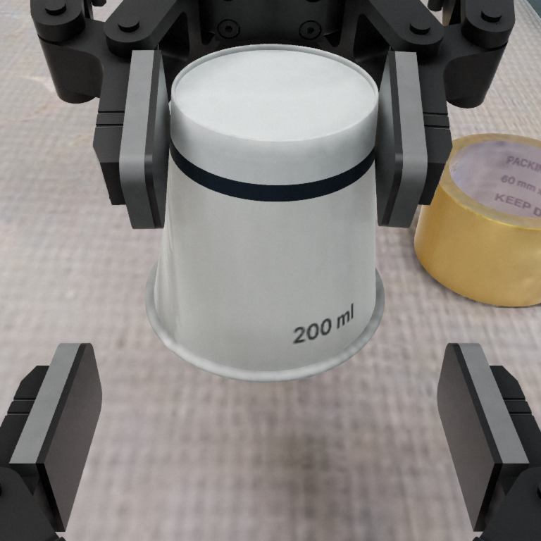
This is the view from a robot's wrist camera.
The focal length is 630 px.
So how far away from us is the spot at pixel (45,80) in this picture? Use centimetres. approximately 54.6 cm
camera to the spot at pixel (327,381) longer than camera to the spot at pixel (355,22)? yes
When you look at this picture and think about how far things are from the camera, which would you say is nearer, the spot at pixel (36,344) or the spot at pixel (79,500)? the spot at pixel (79,500)
how far away is the spot at pixel (36,344) from the spot at pixel (45,80)
Use centimetres. approximately 30.6 cm
